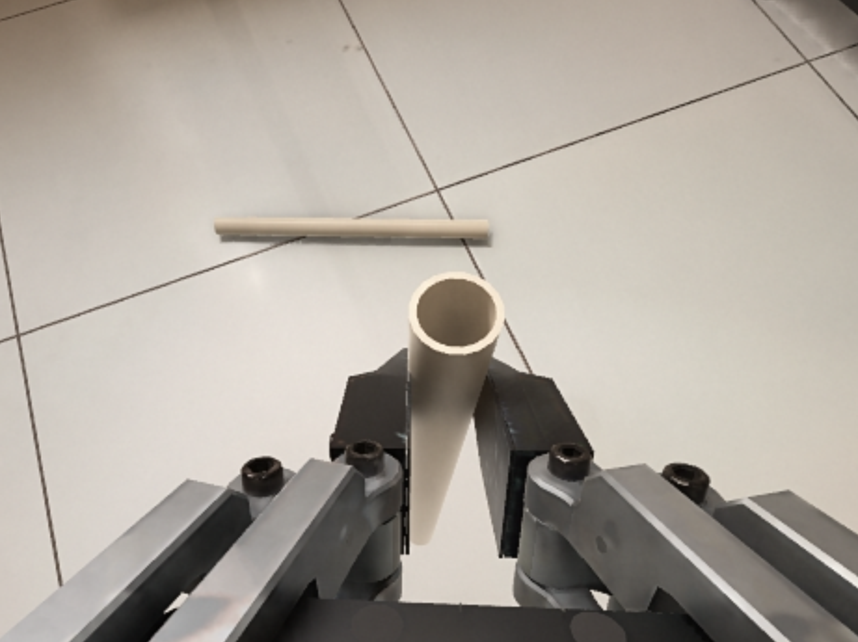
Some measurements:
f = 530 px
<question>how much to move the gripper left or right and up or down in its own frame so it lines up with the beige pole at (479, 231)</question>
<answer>right: 5.4 cm, down: 2.6 cm</answer>
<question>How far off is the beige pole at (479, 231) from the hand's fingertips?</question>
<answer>37.4 cm</answer>
